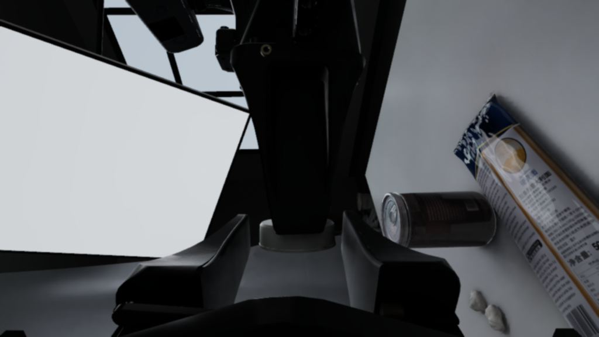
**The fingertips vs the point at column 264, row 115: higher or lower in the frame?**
Lower.

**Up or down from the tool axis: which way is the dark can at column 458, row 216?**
down

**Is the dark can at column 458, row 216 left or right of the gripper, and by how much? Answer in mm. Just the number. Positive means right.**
193

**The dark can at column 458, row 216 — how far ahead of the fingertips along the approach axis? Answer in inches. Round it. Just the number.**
7

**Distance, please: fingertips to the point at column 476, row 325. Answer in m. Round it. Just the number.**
0.38

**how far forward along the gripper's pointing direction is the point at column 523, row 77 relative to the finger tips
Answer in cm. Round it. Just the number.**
18

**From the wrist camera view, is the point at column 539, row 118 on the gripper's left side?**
No.

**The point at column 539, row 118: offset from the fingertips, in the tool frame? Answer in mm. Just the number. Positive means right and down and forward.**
[241, -34, 151]

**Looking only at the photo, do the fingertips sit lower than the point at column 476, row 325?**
No.

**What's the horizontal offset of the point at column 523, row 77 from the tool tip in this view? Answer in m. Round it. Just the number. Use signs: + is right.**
0.24

